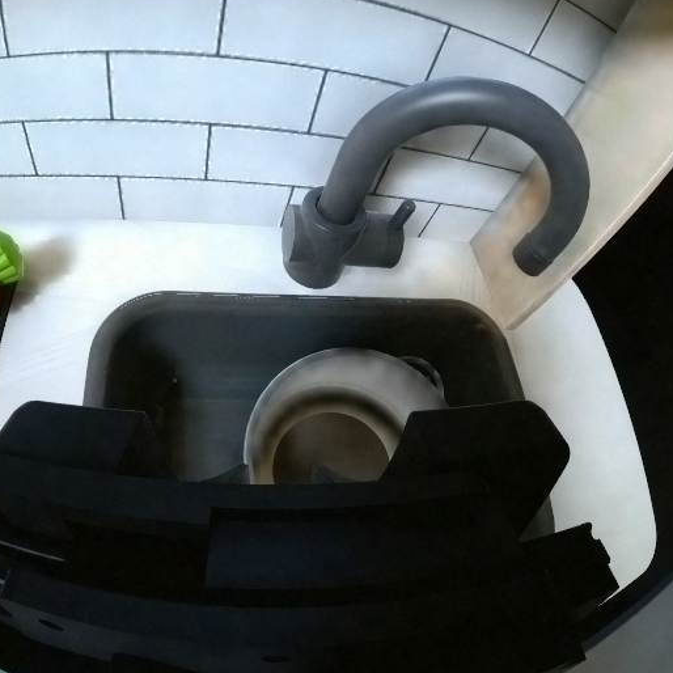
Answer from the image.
1. i need the depth for the tap spout @ (379, 122)
14.6 centimeters
2. Estimate depth: the tap lever @ (396, 228).
21.5 centimeters
3. Is the point at (654, 292) or is the point at (4, 41) the farther one from the camera?
the point at (654, 292)
4. Length of the straight line joining the tap spout @ (379, 122) and the point at (215, 457)?
20.0 centimeters
5. From this vantage point, how far off is the point at (418, 259)?
27.0 centimeters
